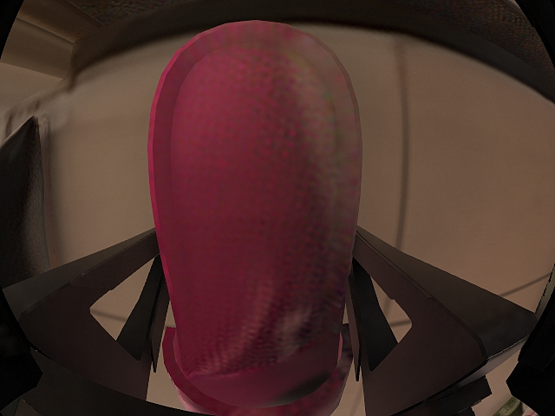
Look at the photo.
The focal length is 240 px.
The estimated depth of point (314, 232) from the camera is 89 mm.
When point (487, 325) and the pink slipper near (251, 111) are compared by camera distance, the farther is the pink slipper near (251, 111).
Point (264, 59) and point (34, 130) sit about 154 mm from each other.
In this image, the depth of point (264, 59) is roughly 73 mm.
